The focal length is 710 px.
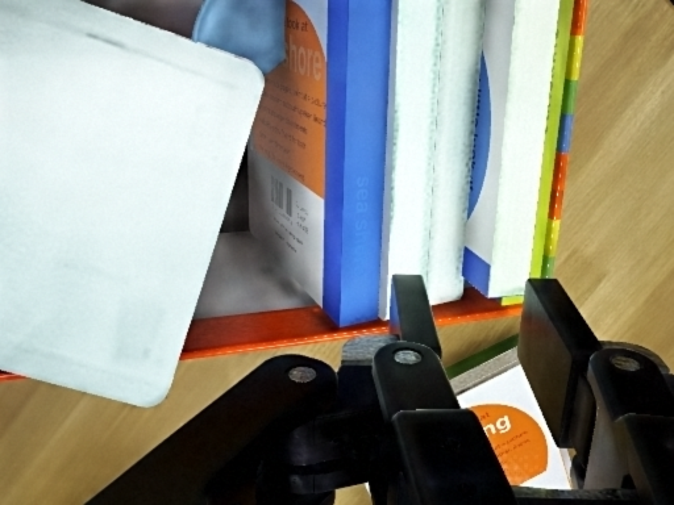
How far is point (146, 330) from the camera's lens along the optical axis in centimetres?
18.8

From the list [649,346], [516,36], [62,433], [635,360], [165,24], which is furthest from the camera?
[649,346]

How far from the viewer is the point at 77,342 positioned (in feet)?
0.60

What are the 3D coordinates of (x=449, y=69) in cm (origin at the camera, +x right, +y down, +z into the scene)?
(3.1, -5.0, 19.6)

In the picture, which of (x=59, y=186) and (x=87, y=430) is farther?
(x=87, y=430)

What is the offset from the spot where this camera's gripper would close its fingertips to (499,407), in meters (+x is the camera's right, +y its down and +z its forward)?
(0.042, 0.056, 0.155)

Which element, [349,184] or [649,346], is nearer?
[349,184]

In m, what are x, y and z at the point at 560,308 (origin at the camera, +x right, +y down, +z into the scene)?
(0.047, 0.012, 0.152)

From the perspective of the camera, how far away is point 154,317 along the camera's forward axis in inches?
7.42

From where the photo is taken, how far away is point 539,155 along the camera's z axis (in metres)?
0.20

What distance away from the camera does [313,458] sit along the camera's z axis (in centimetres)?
12.2

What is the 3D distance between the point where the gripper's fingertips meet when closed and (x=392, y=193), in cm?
4.6

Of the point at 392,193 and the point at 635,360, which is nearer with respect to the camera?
the point at 635,360

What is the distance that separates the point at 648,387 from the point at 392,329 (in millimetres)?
59

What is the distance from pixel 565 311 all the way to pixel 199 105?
11.3 cm

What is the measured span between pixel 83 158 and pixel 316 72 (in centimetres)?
6.9

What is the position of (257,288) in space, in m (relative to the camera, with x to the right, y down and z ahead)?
(-0.027, 0.012, 0.238)

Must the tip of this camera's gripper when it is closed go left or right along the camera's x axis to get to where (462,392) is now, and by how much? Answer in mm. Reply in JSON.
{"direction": "right", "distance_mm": 24}

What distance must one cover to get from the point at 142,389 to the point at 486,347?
20.1cm

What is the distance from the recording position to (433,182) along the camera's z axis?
206 millimetres

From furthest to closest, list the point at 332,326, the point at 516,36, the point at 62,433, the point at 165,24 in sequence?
the point at 62,433
the point at 165,24
the point at 332,326
the point at 516,36

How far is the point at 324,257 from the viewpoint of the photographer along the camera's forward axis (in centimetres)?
21.7

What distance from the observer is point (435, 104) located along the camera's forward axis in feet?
0.65

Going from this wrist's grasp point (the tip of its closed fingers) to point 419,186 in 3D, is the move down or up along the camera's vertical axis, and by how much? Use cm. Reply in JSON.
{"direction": "up", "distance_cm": 3.3}

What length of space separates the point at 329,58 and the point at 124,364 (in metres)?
0.10

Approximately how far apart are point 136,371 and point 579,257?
22.9 cm

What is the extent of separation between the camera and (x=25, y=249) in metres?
0.18
